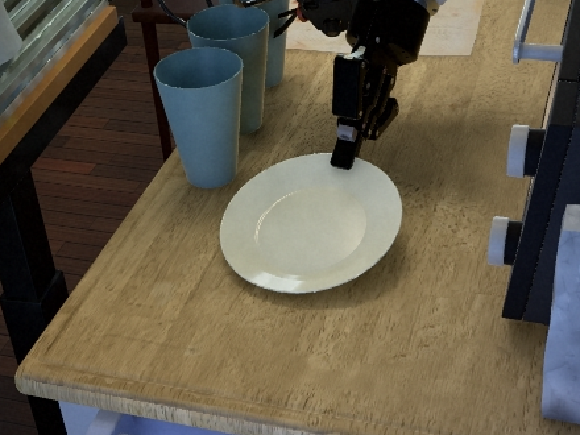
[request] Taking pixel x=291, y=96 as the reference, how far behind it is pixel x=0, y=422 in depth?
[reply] 851 mm
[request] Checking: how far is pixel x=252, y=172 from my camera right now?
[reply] 1086 mm
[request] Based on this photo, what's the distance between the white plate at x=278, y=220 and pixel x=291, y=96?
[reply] 269 mm
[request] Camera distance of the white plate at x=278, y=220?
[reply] 984 mm
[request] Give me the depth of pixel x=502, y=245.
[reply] 823 mm
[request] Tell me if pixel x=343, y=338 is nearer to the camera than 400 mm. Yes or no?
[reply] no
